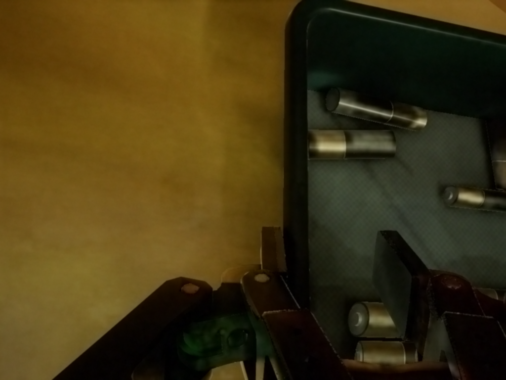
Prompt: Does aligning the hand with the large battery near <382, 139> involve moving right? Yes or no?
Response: Yes

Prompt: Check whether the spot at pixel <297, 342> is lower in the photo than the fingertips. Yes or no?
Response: Yes

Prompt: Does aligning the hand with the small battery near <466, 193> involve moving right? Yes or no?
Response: Yes

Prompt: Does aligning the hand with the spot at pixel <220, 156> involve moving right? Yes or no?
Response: No

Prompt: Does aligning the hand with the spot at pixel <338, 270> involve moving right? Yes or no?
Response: Yes

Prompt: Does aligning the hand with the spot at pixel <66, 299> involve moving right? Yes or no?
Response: No

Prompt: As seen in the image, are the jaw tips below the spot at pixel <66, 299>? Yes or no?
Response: No

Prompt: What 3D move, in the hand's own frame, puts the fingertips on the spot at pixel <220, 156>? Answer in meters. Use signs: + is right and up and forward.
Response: [-0.042, 0.023, 0.056]

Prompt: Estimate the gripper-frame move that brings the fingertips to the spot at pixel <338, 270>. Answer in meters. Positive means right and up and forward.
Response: [0.013, -0.027, 0.037]

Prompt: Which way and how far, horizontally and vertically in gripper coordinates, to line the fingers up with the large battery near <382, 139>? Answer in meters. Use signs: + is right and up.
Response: [0.036, 0.029]

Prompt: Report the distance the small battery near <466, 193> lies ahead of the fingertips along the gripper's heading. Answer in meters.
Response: 0.066

